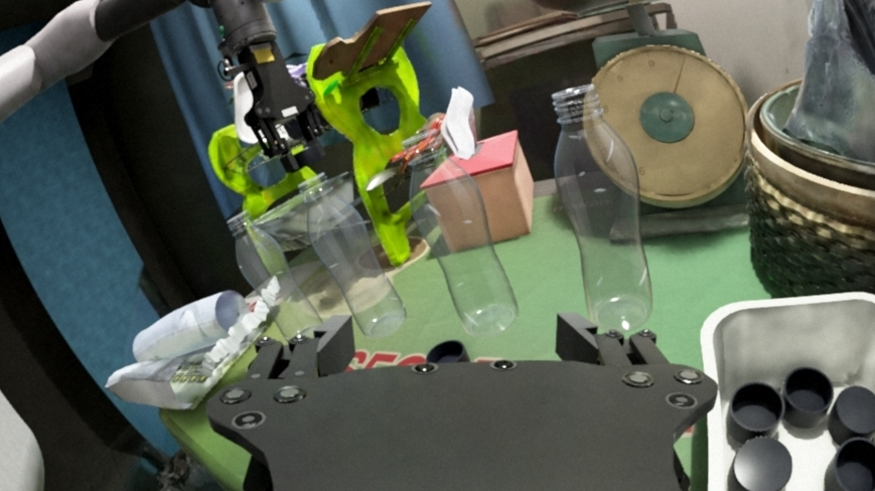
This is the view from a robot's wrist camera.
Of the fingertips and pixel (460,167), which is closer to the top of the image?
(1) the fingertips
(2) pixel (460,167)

(2) pixel (460,167)

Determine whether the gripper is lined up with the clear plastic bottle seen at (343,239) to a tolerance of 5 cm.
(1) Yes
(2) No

(2) No

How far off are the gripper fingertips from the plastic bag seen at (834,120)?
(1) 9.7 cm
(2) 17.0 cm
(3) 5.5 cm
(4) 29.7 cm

(4) 29.7 cm

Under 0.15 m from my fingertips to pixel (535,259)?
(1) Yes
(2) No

(2) No

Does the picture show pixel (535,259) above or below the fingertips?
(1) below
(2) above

(2) above

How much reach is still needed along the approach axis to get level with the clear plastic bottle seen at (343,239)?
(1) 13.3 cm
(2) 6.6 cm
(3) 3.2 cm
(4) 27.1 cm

(4) 27.1 cm

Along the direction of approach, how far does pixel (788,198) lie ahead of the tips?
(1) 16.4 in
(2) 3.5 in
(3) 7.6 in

(2) 3.5 in

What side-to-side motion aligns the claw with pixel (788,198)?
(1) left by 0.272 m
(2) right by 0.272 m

(2) right by 0.272 m

